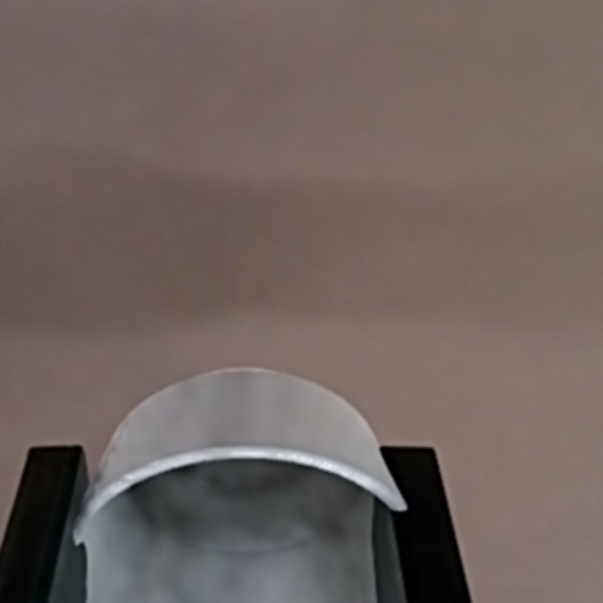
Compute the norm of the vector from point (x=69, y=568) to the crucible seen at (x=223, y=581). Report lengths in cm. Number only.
3.4
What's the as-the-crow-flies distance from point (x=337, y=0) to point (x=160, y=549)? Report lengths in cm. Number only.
9.5
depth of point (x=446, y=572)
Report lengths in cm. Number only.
10.9
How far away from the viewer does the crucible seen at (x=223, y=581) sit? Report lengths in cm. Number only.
14.3
